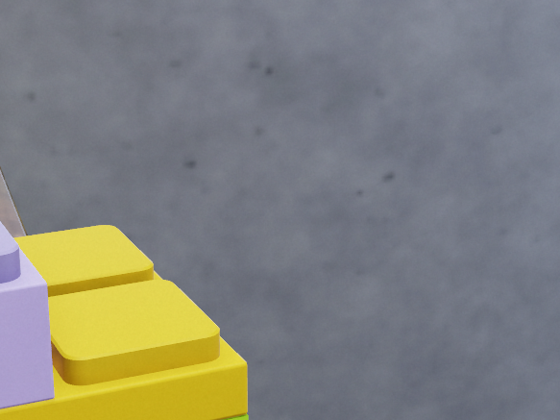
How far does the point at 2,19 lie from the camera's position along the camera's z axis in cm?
82.9

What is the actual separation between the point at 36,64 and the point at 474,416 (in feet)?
1.47

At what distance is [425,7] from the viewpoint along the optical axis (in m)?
0.91

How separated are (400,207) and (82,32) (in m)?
0.27

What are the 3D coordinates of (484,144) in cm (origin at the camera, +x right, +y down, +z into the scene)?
(15.0, -4.8, 96.0)

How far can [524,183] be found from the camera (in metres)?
0.98

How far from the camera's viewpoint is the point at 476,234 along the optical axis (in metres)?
0.98

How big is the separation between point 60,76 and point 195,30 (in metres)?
0.10

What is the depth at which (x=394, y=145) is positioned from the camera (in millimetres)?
939

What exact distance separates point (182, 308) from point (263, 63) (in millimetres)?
685

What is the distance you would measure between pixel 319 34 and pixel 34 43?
0.20m

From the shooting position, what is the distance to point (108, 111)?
2.849ft

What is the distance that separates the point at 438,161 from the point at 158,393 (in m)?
0.77

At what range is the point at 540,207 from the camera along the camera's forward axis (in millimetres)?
991

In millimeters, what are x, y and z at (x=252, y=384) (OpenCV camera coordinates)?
(-21, 131, 965)

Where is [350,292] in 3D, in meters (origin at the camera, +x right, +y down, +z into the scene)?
(0.052, 0.062, 0.965)

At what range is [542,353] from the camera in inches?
40.66

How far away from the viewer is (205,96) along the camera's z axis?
2.905 feet
